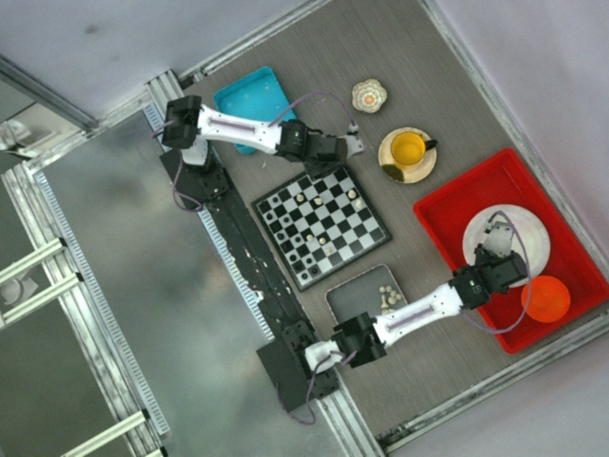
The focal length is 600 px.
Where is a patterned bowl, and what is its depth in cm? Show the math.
Location: (372, 91)
Edge pixels: (354, 109), (380, 83)
Size in pixels = √((380 − 354)² + (109 − 83)²) = 37 px
Physical size ≈ 9.9 cm
Depth = focal length × physical size ÷ size in pixels = 600 × 9.9 ÷ 37 = 160.5 cm
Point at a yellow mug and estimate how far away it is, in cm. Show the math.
Location: (408, 157)
Edge pixels: (394, 164), (420, 136)
Size in pixels = √((420 − 394)² + (164 − 136)²) = 38 px
Physical size ≈ 9.9 cm
Depth = focal length × physical size ÷ size in pixels = 600 × 9.9 ÷ 38 = 156.3 cm
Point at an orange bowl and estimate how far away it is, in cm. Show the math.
Location: (548, 293)
Edge pixels: (545, 322), (552, 276)
Size in pixels = √((552 − 545)² + (322 − 276)²) = 47 px
Physical size ≈ 11.3 cm
Depth = focal length × physical size ÷ size in pixels = 600 × 11.3 ÷ 47 = 144.3 cm
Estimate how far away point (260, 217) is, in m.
1.66
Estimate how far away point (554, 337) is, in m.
1.52
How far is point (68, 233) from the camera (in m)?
1.75
